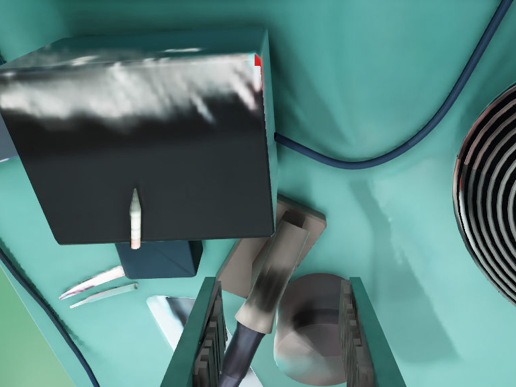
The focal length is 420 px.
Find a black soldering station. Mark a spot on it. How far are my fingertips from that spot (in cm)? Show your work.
Where the fingertips would meet: at (282, 305), depth ≈ 15.9 cm
Black soldering station: at (164, 123), depth ≈ 21.7 cm
Forward = object depth − fingertip depth = 21.7 − 15.9 = 5.8 cm
Right of the fingertips ≈ -6.1 cm
Down from the fingertips ≈ -7.9 cm
Total distance = √(forward² + right² + down²) = √(5.8² + (-6.1)² + (-7.9)²) = 11.5 cm
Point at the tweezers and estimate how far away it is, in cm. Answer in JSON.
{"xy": [84, 285], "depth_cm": 39.9}
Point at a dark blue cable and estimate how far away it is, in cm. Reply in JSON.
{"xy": [479, 50], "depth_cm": 28.1}
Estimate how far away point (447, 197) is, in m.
0.349
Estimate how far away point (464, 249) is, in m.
0.378
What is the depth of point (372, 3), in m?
0.272
